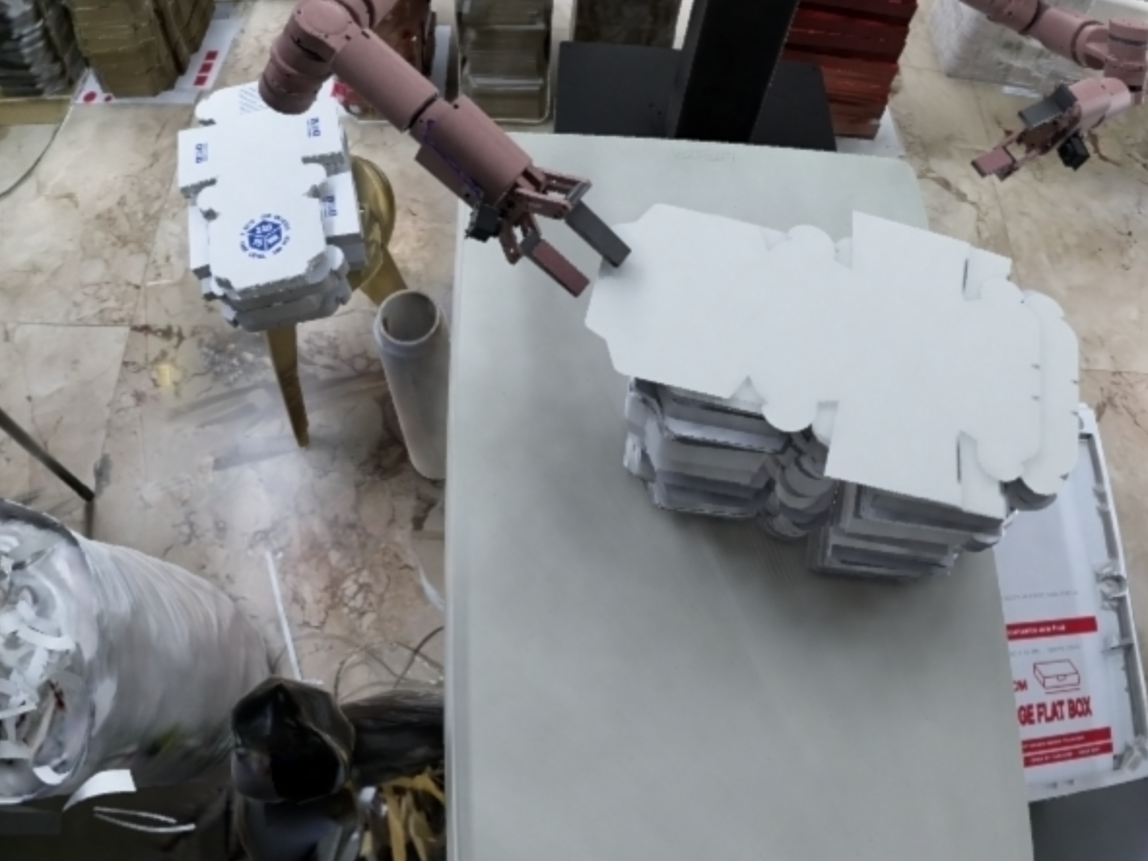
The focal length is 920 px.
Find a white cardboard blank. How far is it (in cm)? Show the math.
Location: (704, 317)
Opposite edges: (596, 276), (1038, 397)
Size in the image = √((1038 - 596)² + (397 - 276)²) = 458 px
Physical size ≈ 39.6 cm
Distance = focal length × physical size / size in the image = 920 × 39.6 / 458 = 79.5 cm
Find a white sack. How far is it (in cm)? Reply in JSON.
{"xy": [121, 667], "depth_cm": 93.0}
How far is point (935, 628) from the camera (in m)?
0.95
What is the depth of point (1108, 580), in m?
1.44
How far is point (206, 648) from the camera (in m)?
1.21
